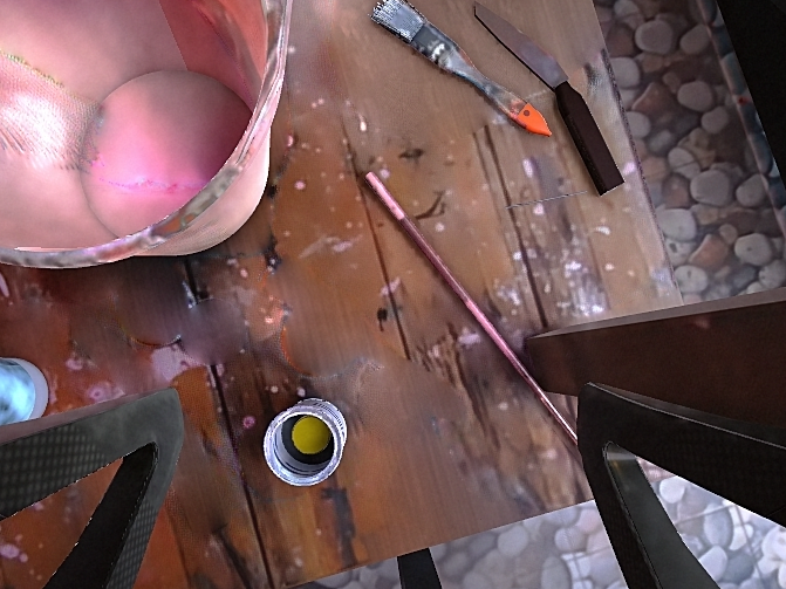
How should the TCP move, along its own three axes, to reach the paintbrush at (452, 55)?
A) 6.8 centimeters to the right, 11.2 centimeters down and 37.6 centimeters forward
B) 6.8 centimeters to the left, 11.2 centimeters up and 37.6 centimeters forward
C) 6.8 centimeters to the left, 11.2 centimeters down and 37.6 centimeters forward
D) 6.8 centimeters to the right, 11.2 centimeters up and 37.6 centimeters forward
D) 6.8 centimeters to the right, 11.2 centimeters up and 37.6 centimeters forward
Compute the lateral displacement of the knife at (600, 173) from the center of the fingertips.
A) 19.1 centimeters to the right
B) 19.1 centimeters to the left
A) 19.1 centimeters to the right
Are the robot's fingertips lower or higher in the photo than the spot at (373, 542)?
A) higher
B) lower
A) higher
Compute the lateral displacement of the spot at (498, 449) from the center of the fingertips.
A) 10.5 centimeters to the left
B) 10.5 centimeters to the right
B) 10.5 centimeters to the right
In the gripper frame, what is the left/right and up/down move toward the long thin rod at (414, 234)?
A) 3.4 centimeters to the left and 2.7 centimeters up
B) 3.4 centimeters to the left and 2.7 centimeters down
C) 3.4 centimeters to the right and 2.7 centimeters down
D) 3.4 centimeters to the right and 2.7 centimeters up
C) 3.4 centimeters to the right and 2.7 centimeters down
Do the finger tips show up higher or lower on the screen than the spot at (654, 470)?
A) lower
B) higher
B) higher
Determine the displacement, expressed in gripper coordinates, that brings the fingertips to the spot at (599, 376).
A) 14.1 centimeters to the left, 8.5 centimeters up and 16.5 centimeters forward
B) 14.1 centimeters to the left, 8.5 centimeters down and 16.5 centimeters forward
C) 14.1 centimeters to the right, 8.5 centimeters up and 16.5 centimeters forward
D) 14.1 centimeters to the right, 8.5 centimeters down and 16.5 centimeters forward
D) 14.1 centimeters to the right, 8.5 centimeters down and 16.5 centimeters forward
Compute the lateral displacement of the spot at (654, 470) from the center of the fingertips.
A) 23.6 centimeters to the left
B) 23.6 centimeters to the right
B) 23.6 centimeters to the right
